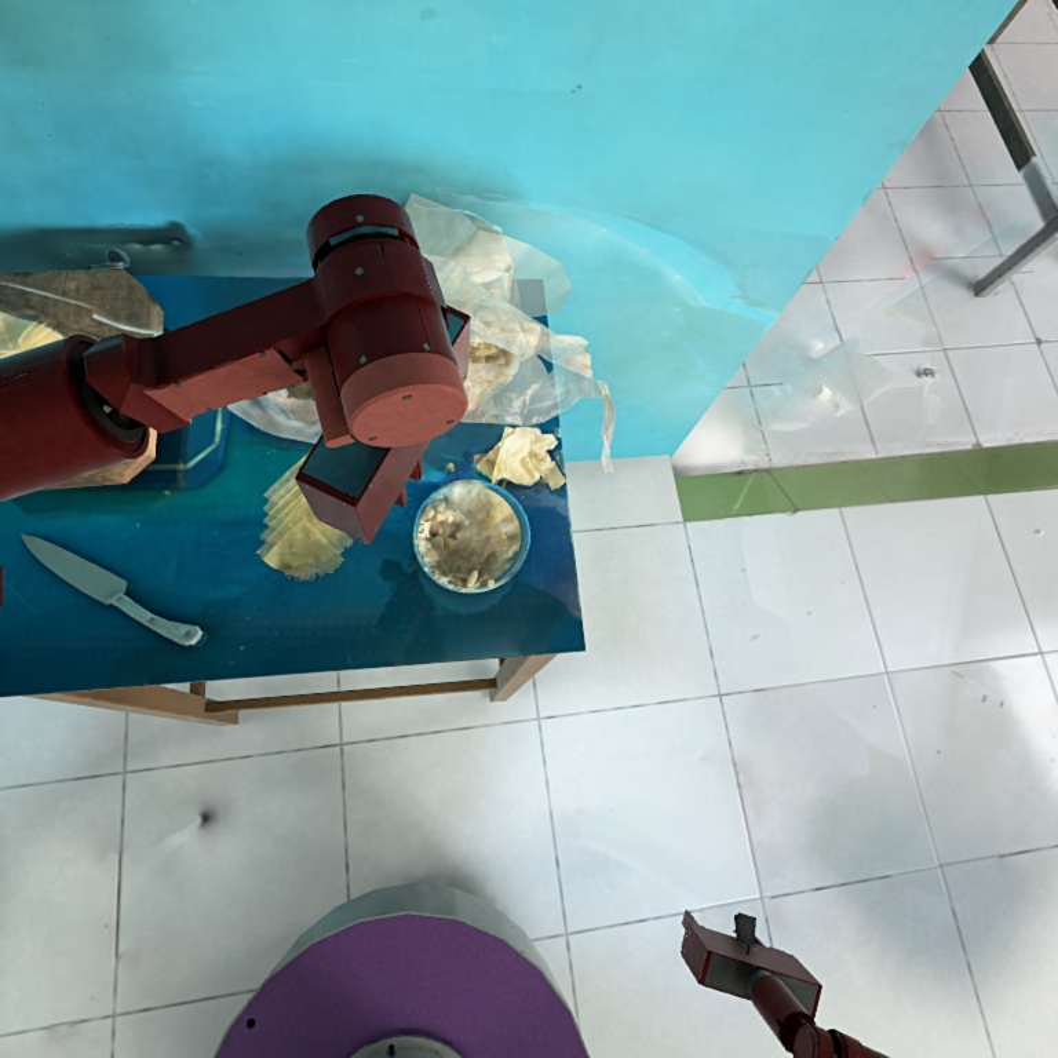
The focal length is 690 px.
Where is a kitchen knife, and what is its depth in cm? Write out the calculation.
Pixel: (47, 551)
Edges: (25, 543), (200, 638)
Size in the image = sqrt((200 - 25)^2 + (638 - 543)^2) = 199 px
Real size: about 20.3 cm
Distance = focal length * real size / size in the image = 690 * 20.3 / 199 = 70.4 cm
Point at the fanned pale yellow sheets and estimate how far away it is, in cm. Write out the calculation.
Pixel: (301, 562)
Edges: (282, 538), (320, 576)
Size in the image = sqrt((320 - 282)^2 + (576 - 538)^2) = 54 px
Real size: about 5.8 cm
Distance = focal length * real size / size in the image = 690 * 5.8 / 54 = 74.1 cm
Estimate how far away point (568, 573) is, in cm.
75.7
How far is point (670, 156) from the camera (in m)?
0.799
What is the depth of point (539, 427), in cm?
80.9
